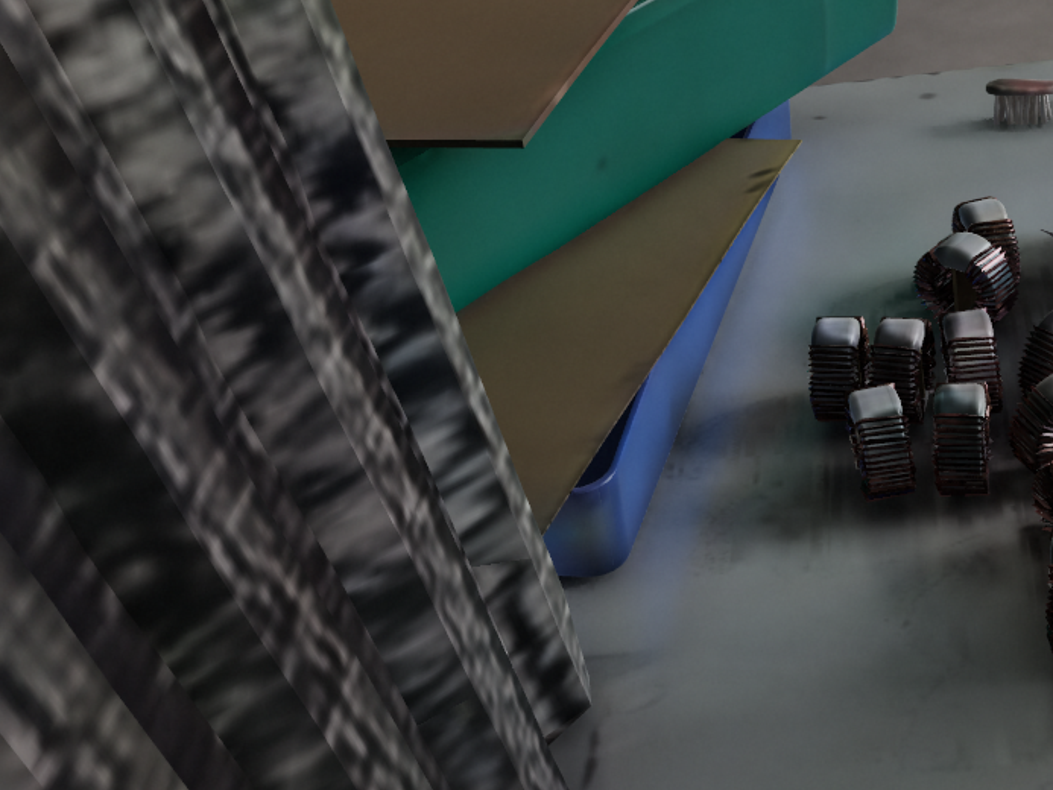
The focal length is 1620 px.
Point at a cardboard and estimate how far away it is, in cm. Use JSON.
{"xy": [544, 318], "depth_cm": 55.5}
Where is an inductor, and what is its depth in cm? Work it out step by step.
Location: (958, 409)
Opposite edges: (960, 383), (964, 495)
Span in pixels = √((964 - 960)² + (495 - 383)²) = 112 px
Physical span ≈ 3.5 cm
Distance from the camera = focal length × physical span / span in pixels = 1620 × 3.5 / 112 = 50.6 cm
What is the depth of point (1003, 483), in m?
0.52
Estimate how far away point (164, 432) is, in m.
0.29
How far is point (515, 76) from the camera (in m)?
0.54
